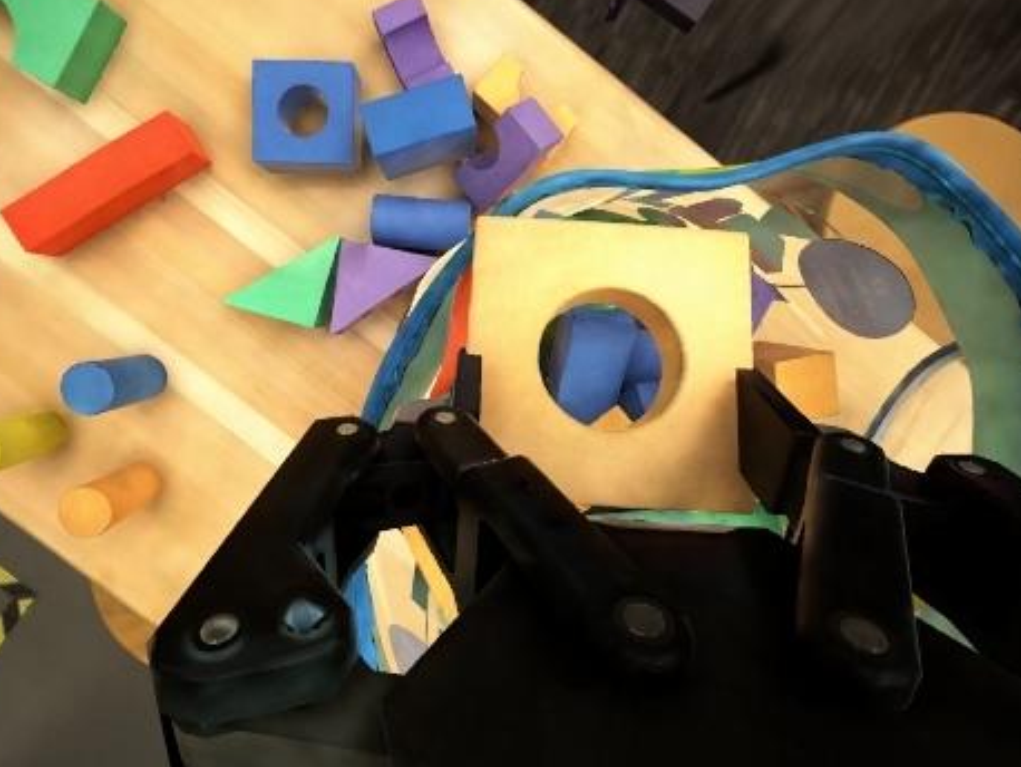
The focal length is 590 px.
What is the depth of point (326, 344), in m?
0.488
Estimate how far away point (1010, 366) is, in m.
0.240
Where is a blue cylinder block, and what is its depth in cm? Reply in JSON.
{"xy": [433, 232], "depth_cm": 44.6}
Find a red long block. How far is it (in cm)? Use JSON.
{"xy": [141, 157], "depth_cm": 44.0}
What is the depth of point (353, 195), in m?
0.479
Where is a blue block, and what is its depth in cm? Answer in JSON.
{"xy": [402, 132], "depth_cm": 40.1}
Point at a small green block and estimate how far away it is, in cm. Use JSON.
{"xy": [302, 293], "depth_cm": 44.7}
